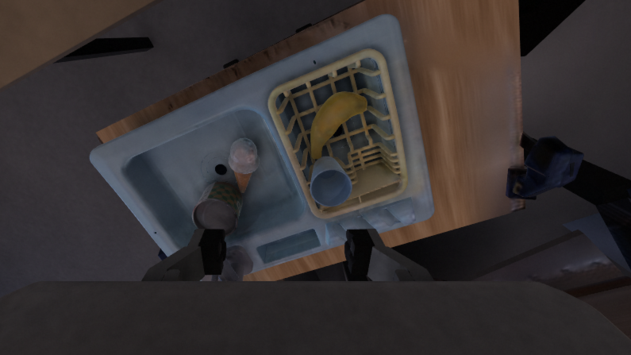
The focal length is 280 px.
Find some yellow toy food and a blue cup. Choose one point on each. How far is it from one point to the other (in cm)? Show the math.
Yellow toy food: pixel (340, 106), depth ≈ 33.3 cm
Blue cup: pixel (326, 185), depth ≈ 37.8 cm
Gap in the image plane ≈ 9.4 cm
Depth gap = 37.8 - 33.3 = 4.5 cm
Total distance = √(gap in the image plane² + depth gap²) = √(9.4² + 4.5²) = 10.4 cm
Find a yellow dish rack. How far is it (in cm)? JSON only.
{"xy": [367, 180], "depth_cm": 37.7}
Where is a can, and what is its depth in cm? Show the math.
Position in the image: (226, 194)
Edge pixels: (205, 189), (242, 204)
Size in pixels = √((242 - 205)² + (204 - 189)²) = 40 px
True size ≈ 5.9 cm
Distance = focal length · true size / size in pixels = 280 · 5.9 / 40 = 41.3 cm
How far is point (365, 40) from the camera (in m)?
0.288
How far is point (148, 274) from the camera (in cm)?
11.4
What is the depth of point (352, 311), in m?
0.088
